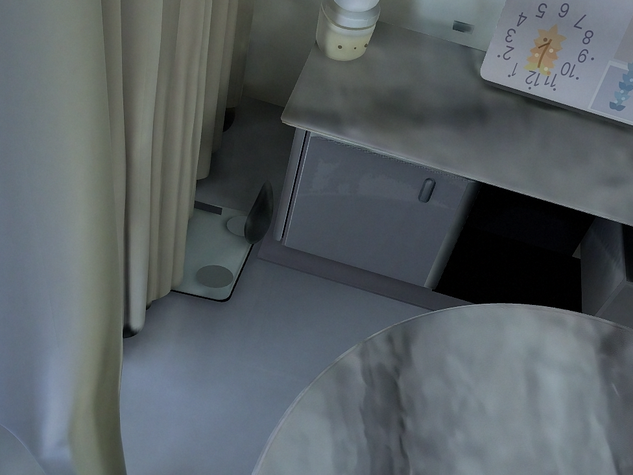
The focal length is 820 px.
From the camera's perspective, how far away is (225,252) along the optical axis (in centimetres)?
162.1

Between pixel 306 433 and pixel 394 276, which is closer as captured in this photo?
pixel 306 433

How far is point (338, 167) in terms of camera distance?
1.50 m

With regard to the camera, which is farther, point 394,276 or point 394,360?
point 394,276

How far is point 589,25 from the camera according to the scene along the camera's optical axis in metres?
1.51

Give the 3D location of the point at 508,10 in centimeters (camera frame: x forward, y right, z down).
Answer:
(152.4, 35.5, -42.1)

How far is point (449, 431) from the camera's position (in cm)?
108.3

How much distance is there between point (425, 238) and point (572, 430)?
0.54 metres

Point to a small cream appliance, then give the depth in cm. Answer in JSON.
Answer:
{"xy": [336, 28], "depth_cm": 149.4}

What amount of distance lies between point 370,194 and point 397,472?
623 mm

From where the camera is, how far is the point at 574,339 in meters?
1.24

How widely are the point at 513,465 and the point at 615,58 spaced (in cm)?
83.5

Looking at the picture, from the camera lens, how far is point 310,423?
1053 millimetres

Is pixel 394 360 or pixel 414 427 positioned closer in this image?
pixel 414 427

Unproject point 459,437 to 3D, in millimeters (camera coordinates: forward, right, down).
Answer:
(1080, 188, 262)

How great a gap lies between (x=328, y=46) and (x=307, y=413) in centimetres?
74.7

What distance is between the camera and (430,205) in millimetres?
1511

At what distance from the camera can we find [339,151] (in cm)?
147.3
